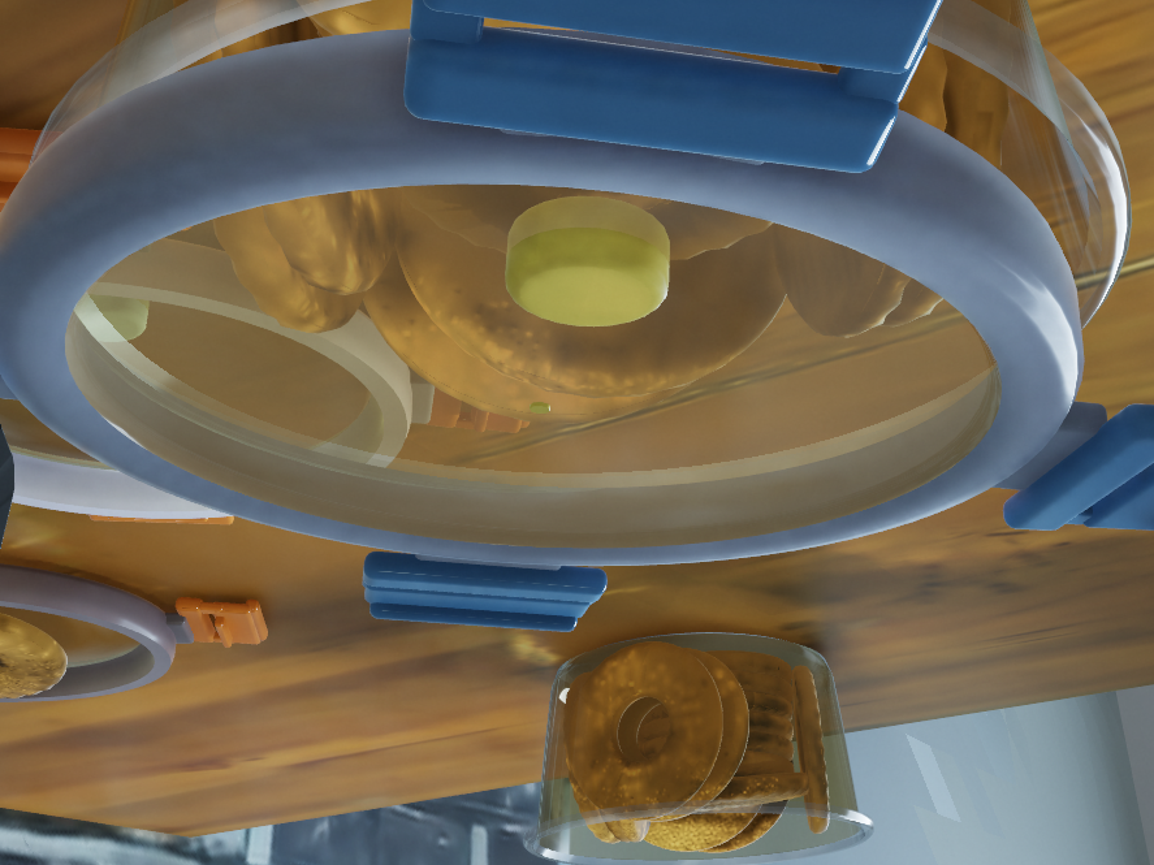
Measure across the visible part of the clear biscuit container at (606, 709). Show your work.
Real size ~ 10.1 cm
Edges: (543, 750), (847, 750)
Size in the image = 847 - 543 = 304 px
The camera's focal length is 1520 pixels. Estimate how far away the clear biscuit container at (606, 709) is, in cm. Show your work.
Distance from the camera = focal length * real size / size in the image = 1520 * 10.1 / 304 = 50.5 cm
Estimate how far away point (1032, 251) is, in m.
0.139
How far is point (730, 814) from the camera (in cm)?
54.5
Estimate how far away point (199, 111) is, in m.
0.123
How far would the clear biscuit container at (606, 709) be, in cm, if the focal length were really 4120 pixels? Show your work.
Distance from the camera = focal length * real size / size in the image = 4120 * 10.1 / 304 = 136.9 cm
